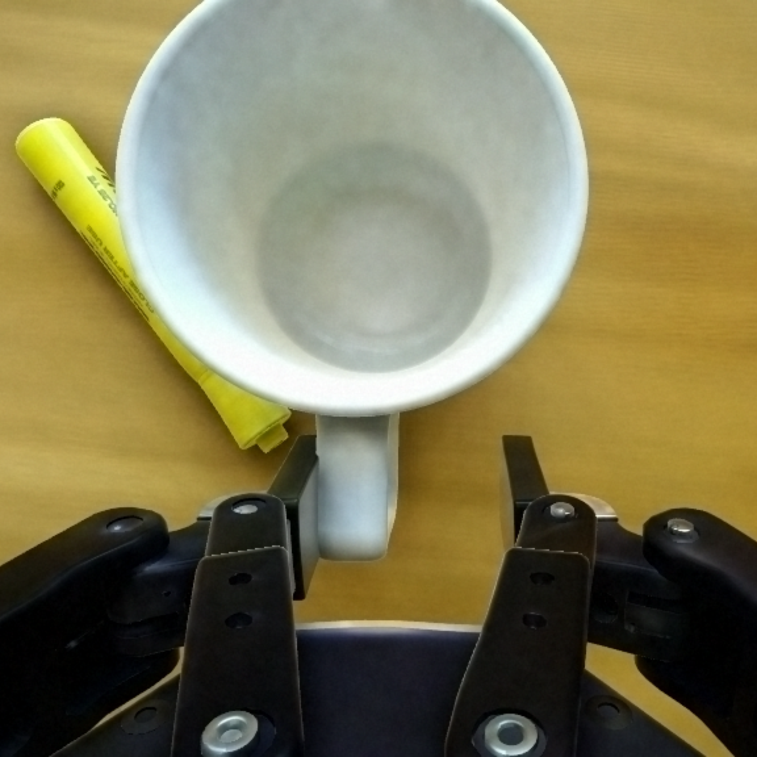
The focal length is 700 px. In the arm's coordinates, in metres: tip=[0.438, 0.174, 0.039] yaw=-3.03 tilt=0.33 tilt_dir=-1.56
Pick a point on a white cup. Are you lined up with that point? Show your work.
White cup: at (447, 209)
Spot straight below the gripper: (415, 455)
Error right in the picture ≈ 0.010 m
Error up in the picture ≈ 0.079 m
Picture right, in the arm's axes = (cos(yaw), sin(yaw)) = (cos(-3.03), sin(-3.03)) = (-0.994, -0.111)
Picture up, in the arm's axes = (-sin(yaw), cos(yaw)) = (0.111, -0.994)
Move = error right * picture right + error up * picture up = 0.010 * (-0.994, -0.111) + 0.079 * (0.111, -0.994) = (-0.001, -0.080) m
Target = tip + move = (0.438, 0.174) + (-0.001, -0.080) = (0.437, 0.094) m
Distance to move = sqrt((-0.001)^2 + (-0.080)^2) = 0.080 m
Lined up (within 0.02 m)? 0.080 >= 0.02, so no
